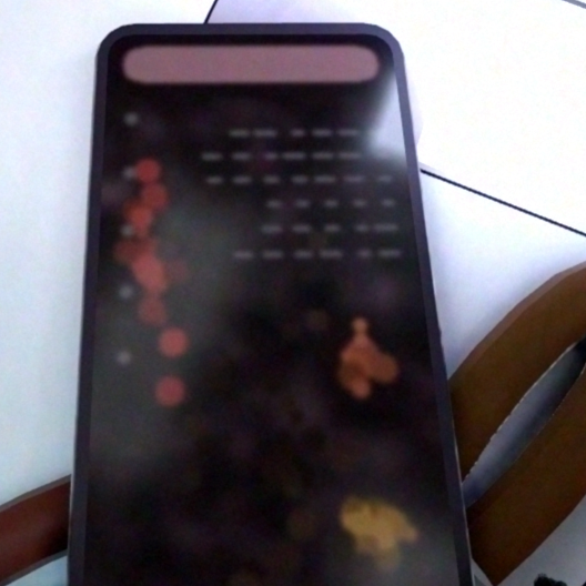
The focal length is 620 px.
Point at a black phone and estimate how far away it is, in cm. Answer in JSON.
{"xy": [244, 572], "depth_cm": 11.4}
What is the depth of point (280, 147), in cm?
14.2
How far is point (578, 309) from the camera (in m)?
0.14
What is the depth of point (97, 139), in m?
0.14
